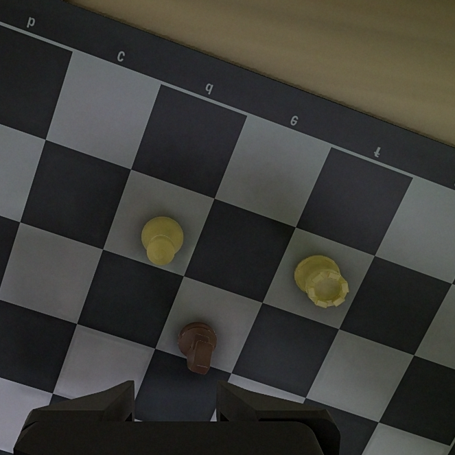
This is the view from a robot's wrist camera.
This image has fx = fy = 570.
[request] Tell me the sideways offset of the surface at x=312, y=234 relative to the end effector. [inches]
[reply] Maybe 2.3 inches to the right.
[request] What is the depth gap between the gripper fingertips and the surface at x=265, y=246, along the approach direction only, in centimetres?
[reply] That'd be 4.1 centimetres.
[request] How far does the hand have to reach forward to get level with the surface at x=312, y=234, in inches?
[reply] Roughly 1.6 inches.
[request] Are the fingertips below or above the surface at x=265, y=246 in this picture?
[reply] The fingertips appear below the surface at x=265, y=246 in the picture.
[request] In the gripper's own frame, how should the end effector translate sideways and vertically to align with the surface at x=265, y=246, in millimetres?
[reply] Go 39 millimetres to the right and 49 millimetres up.
